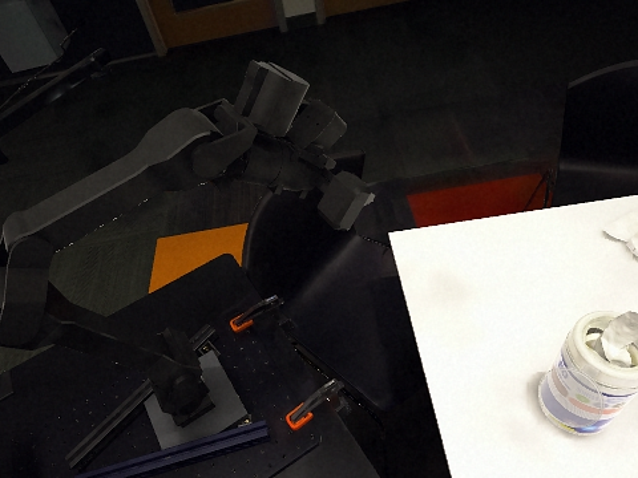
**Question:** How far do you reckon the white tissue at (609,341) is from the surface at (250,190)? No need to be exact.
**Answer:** They're about 1.9 meters apart.

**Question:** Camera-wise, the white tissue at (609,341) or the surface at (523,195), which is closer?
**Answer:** The white tissue at (609,341) is closest.

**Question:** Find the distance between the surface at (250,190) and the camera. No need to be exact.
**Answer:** Roughly 2.4 meters from the viewpoint.

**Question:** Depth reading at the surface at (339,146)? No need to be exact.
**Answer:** About 2.5 meters from the camera.

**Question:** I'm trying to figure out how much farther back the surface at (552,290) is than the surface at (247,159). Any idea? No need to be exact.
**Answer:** Just about 0.5 meters.

